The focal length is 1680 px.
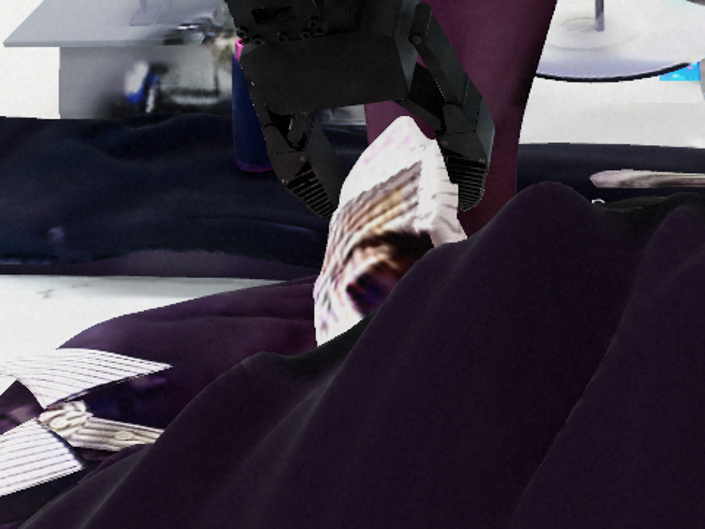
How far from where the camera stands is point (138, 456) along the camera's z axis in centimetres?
51.0

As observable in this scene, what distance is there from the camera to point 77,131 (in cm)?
141.4

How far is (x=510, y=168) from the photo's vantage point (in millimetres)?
1019

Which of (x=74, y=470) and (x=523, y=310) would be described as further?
(x=74, y=470)

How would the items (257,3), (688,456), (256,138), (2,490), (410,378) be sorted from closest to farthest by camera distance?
(688,456)
(410,378)
(257,3)
(2,490)
(256,138)

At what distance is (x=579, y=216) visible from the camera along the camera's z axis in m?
0.487

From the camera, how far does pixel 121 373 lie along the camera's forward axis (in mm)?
1012

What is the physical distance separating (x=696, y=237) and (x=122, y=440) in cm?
54.7

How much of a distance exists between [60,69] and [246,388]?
100.5 centimetres

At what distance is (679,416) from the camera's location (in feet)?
1.320

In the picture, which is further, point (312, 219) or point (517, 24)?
point (312, 219)

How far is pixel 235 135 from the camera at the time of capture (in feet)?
4.340

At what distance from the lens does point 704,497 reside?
1.251 ft

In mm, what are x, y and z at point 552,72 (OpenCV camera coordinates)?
(155, -148, 1294)

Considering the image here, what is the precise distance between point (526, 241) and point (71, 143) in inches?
38.29

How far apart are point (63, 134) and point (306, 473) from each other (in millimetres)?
1028

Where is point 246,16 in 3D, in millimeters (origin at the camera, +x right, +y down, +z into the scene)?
(-49, -114, 774)

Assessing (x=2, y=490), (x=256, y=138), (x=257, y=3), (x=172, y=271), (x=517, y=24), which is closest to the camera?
(x=257, y=3)

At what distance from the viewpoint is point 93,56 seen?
1.449m

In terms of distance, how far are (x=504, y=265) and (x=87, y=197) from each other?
888mm

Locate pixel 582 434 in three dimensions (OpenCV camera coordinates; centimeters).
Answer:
(5.6, 4.1, 40.6)

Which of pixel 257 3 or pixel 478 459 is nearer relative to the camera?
pixel 478 459

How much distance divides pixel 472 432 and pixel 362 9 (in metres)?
0.429
